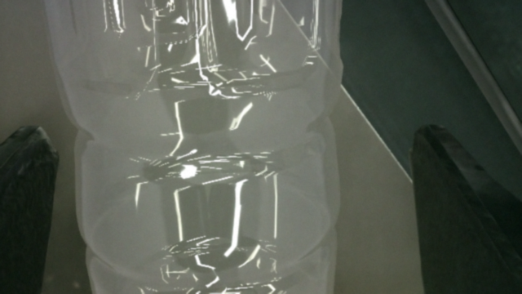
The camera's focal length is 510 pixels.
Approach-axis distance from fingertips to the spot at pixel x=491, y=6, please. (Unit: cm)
about 3.7 cm
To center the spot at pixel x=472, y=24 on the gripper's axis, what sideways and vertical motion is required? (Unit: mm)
65 mm right, 26 mm up
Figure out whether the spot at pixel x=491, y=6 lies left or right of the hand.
right
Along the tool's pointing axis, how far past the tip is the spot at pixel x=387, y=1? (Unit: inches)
about 2.4 in
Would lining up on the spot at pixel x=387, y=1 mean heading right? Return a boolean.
true
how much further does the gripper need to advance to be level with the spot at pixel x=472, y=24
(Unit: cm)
about 3.6 cm
